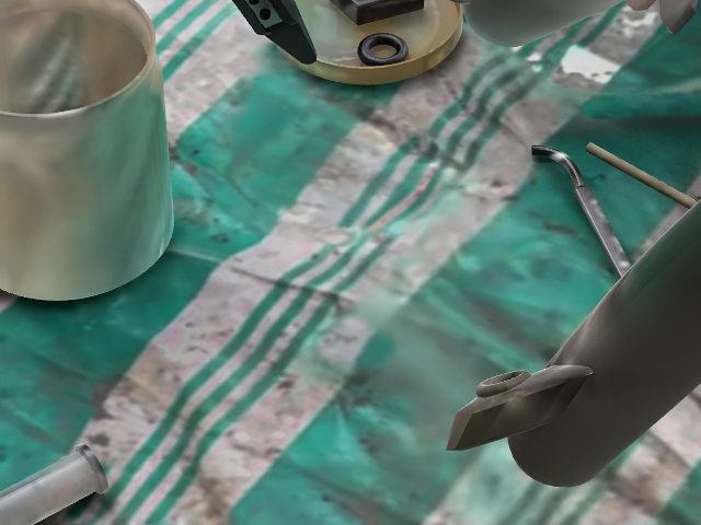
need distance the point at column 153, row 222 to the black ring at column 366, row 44 approx. 0.20m
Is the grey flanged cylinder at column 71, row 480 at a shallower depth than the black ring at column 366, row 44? yes
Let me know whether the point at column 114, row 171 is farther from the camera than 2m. no
